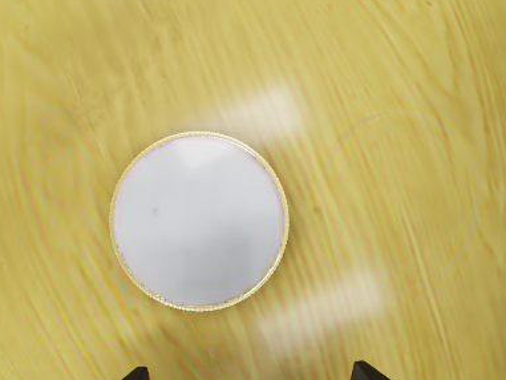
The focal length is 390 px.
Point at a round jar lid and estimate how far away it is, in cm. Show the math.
Location: (193, 231)
Edges: (199, 131), (199, 310)
Span in the image = 310 − 131 = 179 px
Real span ≈ 8.7 cm
Depth = focal length × real span ÷ span in the image = 390 × 8.7 ÷ 179 = 19.0 cm
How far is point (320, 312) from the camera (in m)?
0.207
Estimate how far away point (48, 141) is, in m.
0.187
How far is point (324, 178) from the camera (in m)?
0.196
